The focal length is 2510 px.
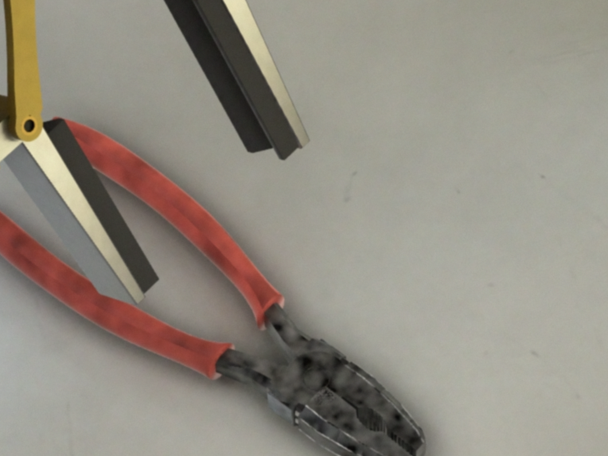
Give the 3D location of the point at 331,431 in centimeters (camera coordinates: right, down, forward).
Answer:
(0.9, 7.0, 86.3)

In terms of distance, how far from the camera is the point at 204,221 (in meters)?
0.909

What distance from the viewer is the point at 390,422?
0.864 metres

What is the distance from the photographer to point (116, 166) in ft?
3.037

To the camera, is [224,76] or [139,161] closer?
[224,76]

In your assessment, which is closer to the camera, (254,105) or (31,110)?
(31,110)

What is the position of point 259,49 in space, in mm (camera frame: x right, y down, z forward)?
(-14, -58, 822)

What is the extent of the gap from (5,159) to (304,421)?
0.151m

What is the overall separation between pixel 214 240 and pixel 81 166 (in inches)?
5.03

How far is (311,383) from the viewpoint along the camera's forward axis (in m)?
0.872

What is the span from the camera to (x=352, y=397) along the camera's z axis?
0.869 meters

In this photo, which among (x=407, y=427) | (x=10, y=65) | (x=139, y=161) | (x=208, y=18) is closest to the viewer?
(x=10, y=65)

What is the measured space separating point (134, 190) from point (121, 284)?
12.8 centimetres

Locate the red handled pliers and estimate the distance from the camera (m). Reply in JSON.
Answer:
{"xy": [296, 389], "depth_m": 0.871}

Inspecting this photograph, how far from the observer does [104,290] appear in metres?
0.818

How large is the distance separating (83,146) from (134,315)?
79 millimetres

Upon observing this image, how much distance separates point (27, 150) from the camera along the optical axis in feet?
2.529

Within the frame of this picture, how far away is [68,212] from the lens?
0.786 m
